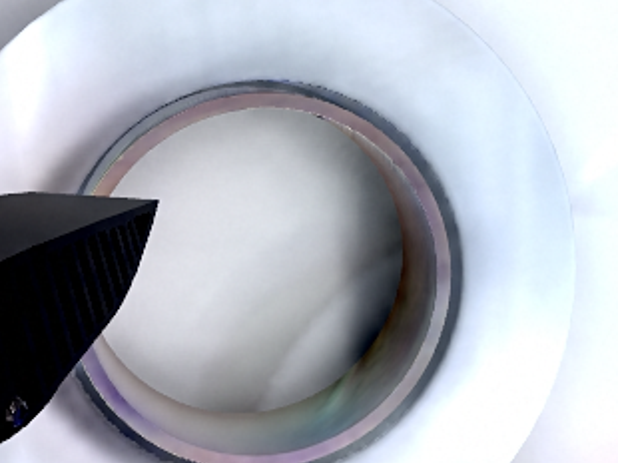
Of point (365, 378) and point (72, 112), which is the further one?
point (365, 378)

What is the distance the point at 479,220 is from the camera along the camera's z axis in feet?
0.82

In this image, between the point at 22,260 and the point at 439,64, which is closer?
the point at 22,260

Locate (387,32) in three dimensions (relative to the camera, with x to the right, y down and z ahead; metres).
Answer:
(0.017, -0.043, 0.239)

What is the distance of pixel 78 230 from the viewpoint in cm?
16.2

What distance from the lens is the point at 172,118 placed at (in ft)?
0.77

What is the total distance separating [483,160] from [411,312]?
0.142ft

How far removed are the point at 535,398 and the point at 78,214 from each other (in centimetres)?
12.8

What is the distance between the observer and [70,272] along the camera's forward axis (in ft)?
0.53

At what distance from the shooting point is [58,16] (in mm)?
227

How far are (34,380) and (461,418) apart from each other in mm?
124

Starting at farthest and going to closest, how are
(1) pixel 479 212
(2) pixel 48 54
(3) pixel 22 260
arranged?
(1) pixel 479 212 → (2) pixel 48 54 → (3) pixel 22 260

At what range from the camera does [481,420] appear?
0.26 meters

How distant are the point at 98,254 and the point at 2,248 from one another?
19 mm

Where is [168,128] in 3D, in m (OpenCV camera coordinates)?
(-0.028, -0.021, 0.235)

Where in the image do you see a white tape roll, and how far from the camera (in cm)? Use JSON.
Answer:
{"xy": [455, 394], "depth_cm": 25.4}

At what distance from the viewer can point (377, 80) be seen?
240mm

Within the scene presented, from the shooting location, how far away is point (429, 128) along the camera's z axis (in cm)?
24.4
